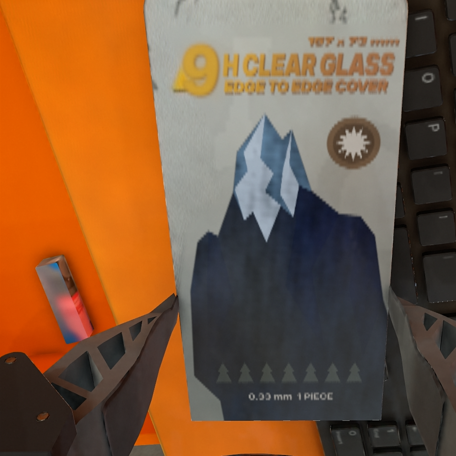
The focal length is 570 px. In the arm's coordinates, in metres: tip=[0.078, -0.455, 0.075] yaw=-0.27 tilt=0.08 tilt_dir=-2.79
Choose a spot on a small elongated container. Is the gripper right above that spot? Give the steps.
Small elongated container: pixel (79, 326)
Where the gripper would land: (292, 236)
Gap right in the picture ≈ -0.174 m
Gap up in the picture ≈ -0.154 m
Picture right, in the arm's axes = (cos(yaw), sin(yaw)) = (cos(-0.27), sin(-0.27)) = (0.964, -0.267)
Picture up, in the arm's axes = (-sin(yaw), cos(yaw)) = (0.267, 0.964)
Move = gap right × picture right + gap up × picture up = -0.174 × (0.964, -0.267) + (-0.154) × (0.267, 0.964) = (-0.209, -0.102) m
New position = tip + move = (0.078, -0.455) + (-0.209, -0.102) = (-0.131, -0.557) m
Length of the move = √((-0.209)² + (-0.102)²) = 0.233 m
Lined up (within 0.02 m)? 0.233 ≥ 0.02, so no
